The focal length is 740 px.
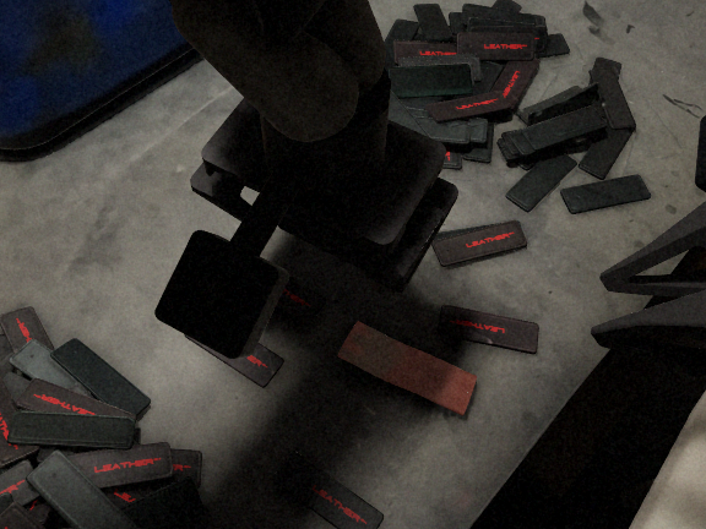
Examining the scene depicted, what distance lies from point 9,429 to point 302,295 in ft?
0.620

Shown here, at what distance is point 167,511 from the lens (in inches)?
15.79

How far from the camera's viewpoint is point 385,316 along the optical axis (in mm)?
486

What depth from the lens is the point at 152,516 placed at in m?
0.399

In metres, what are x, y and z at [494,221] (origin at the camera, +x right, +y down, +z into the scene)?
(0.102, -0.031, 0.528)

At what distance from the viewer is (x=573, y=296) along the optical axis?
19.70 inches

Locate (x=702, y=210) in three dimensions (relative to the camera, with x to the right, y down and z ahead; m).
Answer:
(0.178, -0.028, 0.375)

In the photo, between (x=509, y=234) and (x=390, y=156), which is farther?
(x=509, y=234)

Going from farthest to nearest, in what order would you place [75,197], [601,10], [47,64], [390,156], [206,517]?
[601,10] > [75,197] > [47,64] > [206,517] > [390,156]

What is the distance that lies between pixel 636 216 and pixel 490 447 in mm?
211

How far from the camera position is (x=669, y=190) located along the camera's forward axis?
0.550 m

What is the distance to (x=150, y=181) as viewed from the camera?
1.740 ft

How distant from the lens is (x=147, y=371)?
45.9 cm

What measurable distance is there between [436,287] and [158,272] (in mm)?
188

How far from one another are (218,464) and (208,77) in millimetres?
308

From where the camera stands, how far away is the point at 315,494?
0.424m

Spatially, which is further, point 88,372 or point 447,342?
point 447,342
